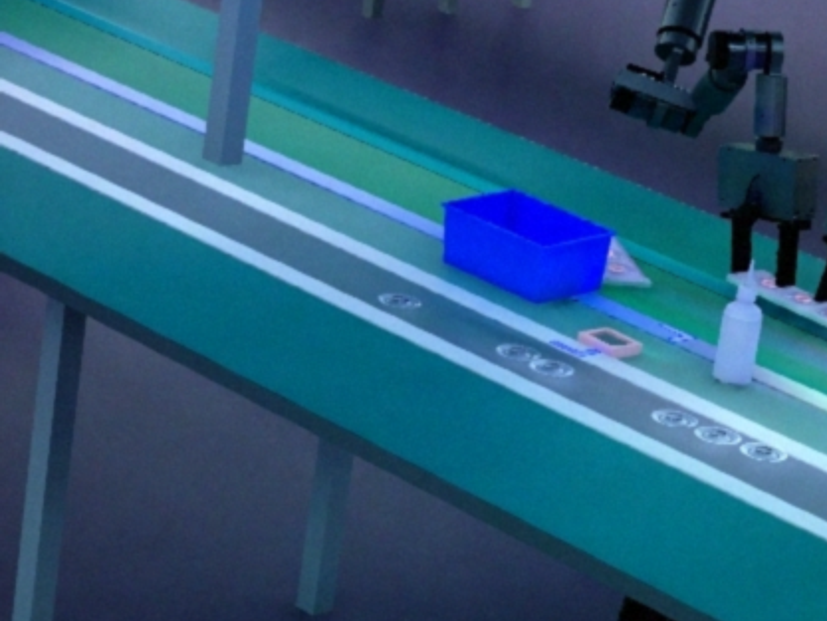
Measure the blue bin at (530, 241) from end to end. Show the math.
Physical span ≈ 22.3 cm
Edge pixels: (444, 211), (602, 279)
Span in pixels = √((602 − 444)² + (279 − 211)²) = 172 px
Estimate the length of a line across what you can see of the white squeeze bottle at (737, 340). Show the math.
Physical span ≈ 11.9 cm
Edge pixels: (730, 384), (747, 289)
Span in pixels = √((747 − 730)² + (384 − 289)²) = 97 px
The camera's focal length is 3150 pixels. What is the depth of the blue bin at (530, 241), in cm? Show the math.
Distance = focal length × physical span / span in pixels = 3150 × 22.3 / 172 = 408.4 cm
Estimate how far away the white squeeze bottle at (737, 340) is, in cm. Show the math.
Distance = focal length × physical span / span in pixels = 3150 × 11.9 / 97 = 386.4 cm
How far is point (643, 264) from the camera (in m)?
4.263
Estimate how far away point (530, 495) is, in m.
3.393
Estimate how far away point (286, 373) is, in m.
3.632
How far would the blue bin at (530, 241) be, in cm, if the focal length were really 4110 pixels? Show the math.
Distance = focal length × physical span / span in pixels = 4110 × 22.3 / 172 = 532.9 cm
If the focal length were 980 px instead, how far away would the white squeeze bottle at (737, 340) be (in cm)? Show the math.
Distance = focal length × physical span / span in pixels = 980 × 11.9 / 97 = 120.2 cm
